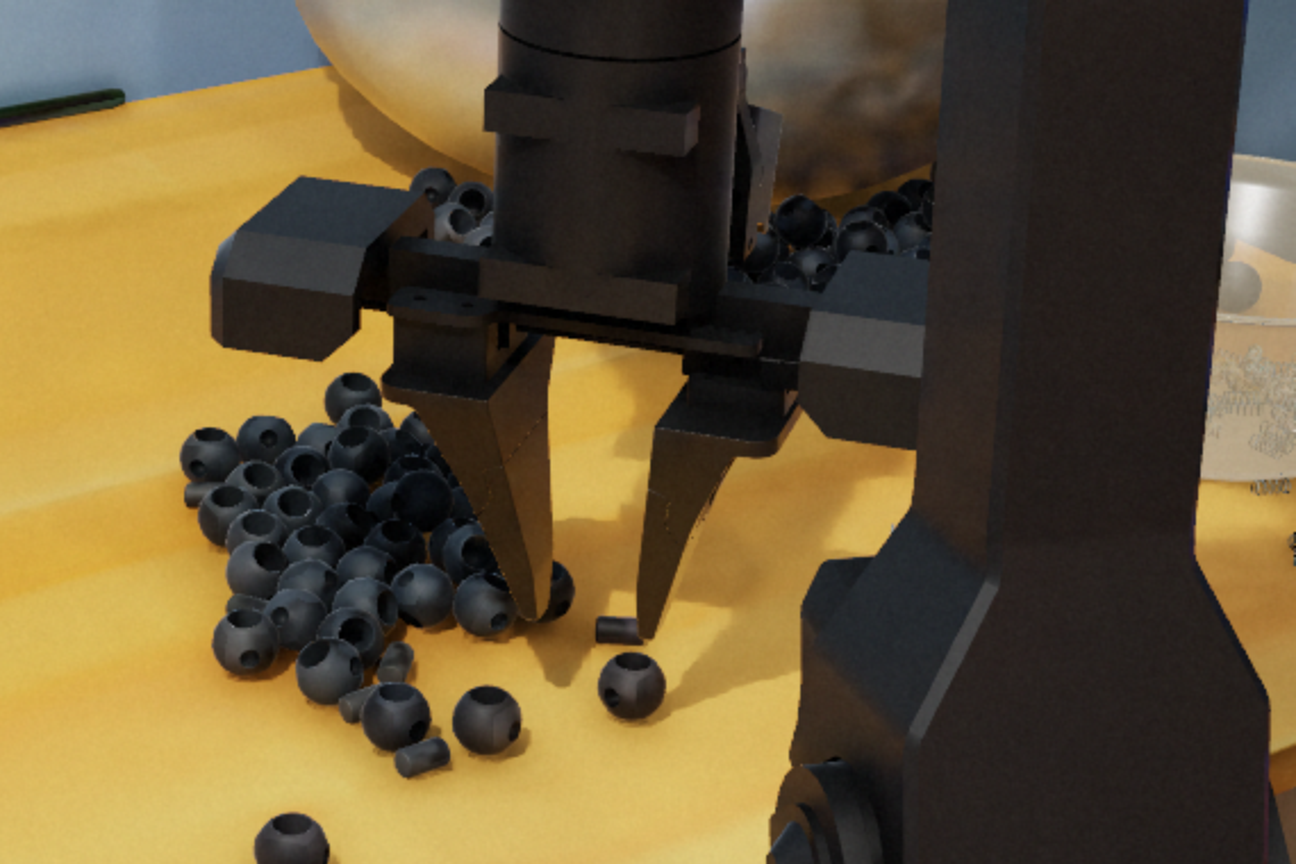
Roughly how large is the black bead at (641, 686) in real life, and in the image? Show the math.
Actual span ≈ 1.7 cm
Edge pixels: (598, 686), (666, 686)
Apparent span = 666 - 598 = 68 px
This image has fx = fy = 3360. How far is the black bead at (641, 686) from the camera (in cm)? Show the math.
Depth = focal length * actual span / apparent span = 3360 * 1.7 / 68 = 84.0 cm
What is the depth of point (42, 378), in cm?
105.4
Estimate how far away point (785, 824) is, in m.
0.596
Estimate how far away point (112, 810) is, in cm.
82.5
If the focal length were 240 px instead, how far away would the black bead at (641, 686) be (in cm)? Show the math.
Depth = focal length * actual span / apparent span = 240 * 1.7 / 68 = 6.0 cm
